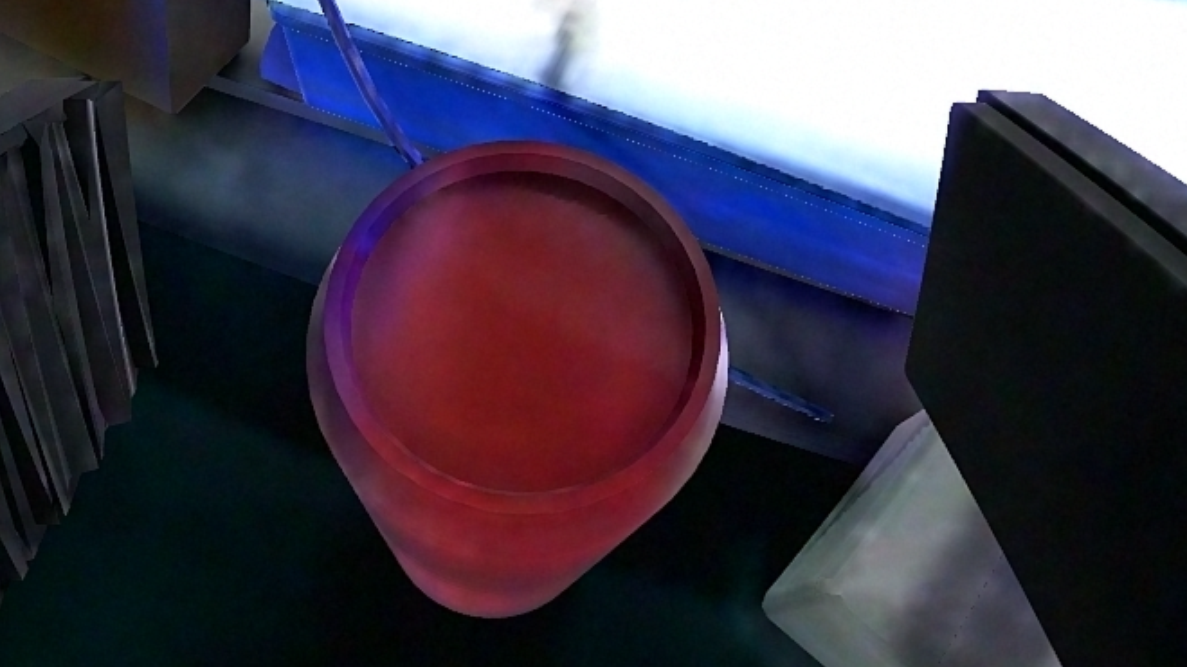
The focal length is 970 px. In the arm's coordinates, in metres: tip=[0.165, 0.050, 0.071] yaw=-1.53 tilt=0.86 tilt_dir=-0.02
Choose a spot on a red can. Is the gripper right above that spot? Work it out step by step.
Red can: at (467, 386)
Going straight down, the gripper lands at: (508, 371)
Offset right in the image ≈ -0.005 m
Offset up in the image ≈ -0.003 m
Image right, in the arm's axes = (cos(yaw), sin(yaw)) = (cos(-1.53), sin(-1.53)) = (0.041, -0.999)
Image up, in the arm's axes = (-sin(yaw), cos(yaw)) = (0.999, 0.041)
Move = offset right × image right + offset up × image up = -0.005 × (0.041, -0.999) + (-0.003) × (0.999, 0.041) = (-0.003, 0.005) m
Target = tip + move = (0.165, 0.050) + (-0.003, 0.005) = (0.162, 0.055) m
Distance to move = √((-0.003)² + 0.005²) = 0.006 m
Lined up (within 0.02 m)? 0.006 < 0.02, so yes
